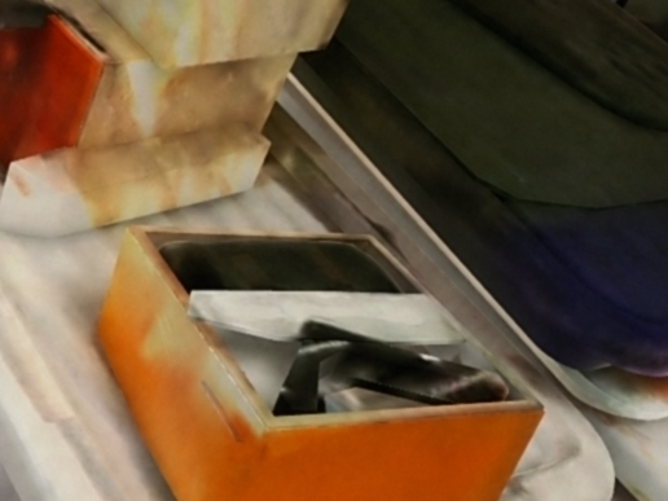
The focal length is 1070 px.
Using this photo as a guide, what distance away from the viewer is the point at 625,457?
56.3cm

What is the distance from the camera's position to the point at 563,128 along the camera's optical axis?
2.161ft

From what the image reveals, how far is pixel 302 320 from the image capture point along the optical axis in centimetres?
41.9

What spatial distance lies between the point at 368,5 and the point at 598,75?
16.8 cm

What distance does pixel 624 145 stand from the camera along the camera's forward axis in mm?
685

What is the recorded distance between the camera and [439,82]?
24.62 inches

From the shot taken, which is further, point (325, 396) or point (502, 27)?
point (502, 27)

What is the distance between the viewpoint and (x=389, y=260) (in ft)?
1.642

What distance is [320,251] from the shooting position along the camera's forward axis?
48.3cm

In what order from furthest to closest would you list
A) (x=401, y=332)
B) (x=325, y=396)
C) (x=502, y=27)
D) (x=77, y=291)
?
(x=502, y=27) → (x=77, y=291) → (x=401, y=332) → (x=325, y=396)

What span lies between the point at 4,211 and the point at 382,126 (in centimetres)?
20.9

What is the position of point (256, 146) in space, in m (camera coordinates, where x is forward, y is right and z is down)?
(0.587, -0.043, -0.057)

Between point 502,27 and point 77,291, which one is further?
point 502,27

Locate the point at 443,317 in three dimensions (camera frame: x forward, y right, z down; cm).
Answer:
(46.5, 4.6, 2.9)

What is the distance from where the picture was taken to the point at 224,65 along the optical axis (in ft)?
1.762

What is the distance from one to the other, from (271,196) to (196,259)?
0.191 m

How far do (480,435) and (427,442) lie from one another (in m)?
0.026
